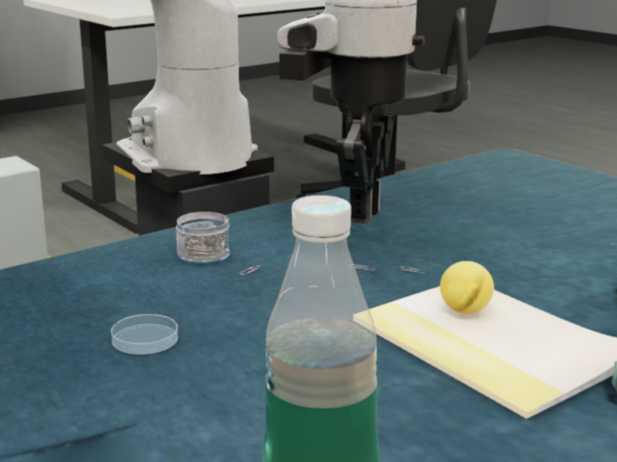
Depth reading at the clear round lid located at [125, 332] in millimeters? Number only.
845

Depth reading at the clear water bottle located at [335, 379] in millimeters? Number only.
500

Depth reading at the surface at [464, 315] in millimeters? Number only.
874

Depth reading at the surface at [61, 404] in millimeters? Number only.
730

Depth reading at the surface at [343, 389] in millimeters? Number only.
504

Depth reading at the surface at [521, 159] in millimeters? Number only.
1396

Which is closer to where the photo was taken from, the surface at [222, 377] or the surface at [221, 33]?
surface at [222, 377]

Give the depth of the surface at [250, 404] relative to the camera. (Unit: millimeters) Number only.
734

